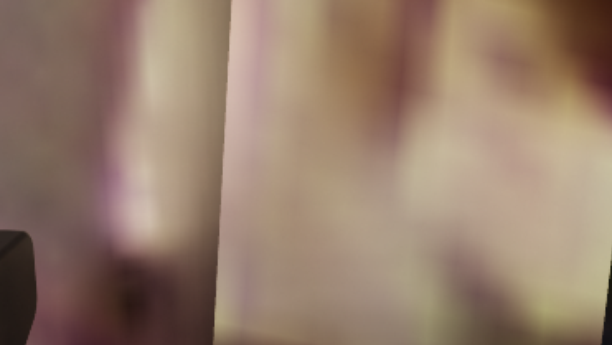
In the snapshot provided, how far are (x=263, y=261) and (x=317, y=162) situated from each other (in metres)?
0.016

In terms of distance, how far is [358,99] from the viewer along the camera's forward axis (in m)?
0.138

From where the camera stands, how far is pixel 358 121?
0.454 ft

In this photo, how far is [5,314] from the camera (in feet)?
0.325

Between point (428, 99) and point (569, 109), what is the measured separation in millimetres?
21

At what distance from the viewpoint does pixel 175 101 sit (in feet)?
0.512

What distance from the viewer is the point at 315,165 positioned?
13.8cm

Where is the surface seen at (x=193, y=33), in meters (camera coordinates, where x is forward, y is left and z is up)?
(0.156, 0.019, 0.023)

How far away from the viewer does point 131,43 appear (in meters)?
0.157

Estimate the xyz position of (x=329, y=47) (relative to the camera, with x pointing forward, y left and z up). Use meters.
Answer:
(0.139, -0.003, 0.019)

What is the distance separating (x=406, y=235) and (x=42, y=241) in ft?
0.198

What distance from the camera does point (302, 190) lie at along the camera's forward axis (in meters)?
0.138

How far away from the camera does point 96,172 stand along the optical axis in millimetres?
156

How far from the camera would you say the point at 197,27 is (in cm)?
15.6

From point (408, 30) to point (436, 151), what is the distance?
0.060 ft

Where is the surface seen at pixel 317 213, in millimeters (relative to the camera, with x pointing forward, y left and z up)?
(138, -2, -6)
